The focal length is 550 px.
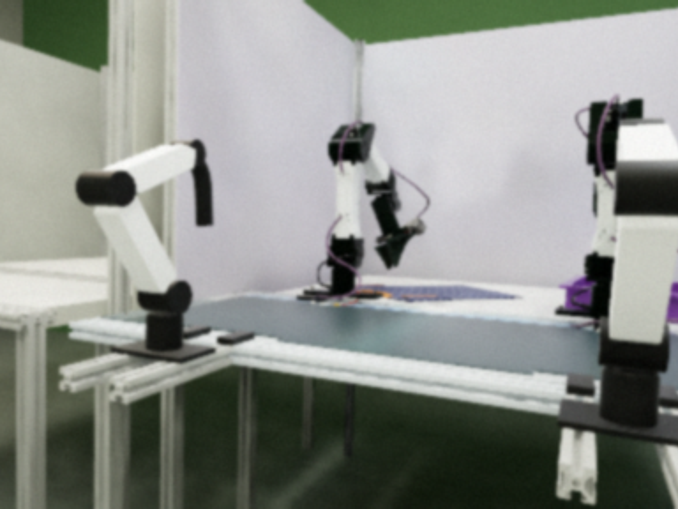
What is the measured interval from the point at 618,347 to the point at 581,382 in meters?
0.152

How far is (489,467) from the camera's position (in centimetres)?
220.3

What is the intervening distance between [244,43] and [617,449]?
2.269 metres

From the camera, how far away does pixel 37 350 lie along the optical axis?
3.724 ft

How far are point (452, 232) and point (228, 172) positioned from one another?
0.965 meters

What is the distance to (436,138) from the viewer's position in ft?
6.855

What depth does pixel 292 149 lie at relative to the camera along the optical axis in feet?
5.785

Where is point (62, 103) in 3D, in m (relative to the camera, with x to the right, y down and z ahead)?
(-1.286, -0.703, 2.539)

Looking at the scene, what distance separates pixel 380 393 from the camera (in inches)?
123.37

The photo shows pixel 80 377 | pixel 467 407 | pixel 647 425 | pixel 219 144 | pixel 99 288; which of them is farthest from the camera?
pixel 467 407

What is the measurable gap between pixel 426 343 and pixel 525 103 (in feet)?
4.436

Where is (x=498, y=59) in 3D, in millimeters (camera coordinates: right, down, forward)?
(580, -708, 1985)

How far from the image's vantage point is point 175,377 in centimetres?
75.8

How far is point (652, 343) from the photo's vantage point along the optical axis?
529 mm

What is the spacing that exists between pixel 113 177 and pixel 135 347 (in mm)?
268

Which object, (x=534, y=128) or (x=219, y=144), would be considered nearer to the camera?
(x=219, y=144)

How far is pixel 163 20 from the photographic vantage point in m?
1.395

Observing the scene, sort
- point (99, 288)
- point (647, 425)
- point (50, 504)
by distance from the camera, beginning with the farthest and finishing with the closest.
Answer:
1. point (50, 504)
2. point (99, 288)
3. point (647, 425)

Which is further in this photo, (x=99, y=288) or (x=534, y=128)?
(x=534, y=128)

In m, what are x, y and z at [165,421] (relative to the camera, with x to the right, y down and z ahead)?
(-0.422, 0.405, 1.325)

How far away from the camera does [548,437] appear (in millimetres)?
2542

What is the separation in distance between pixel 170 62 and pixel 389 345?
2.814 ft

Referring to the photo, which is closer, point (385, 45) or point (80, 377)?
point (80, 377)
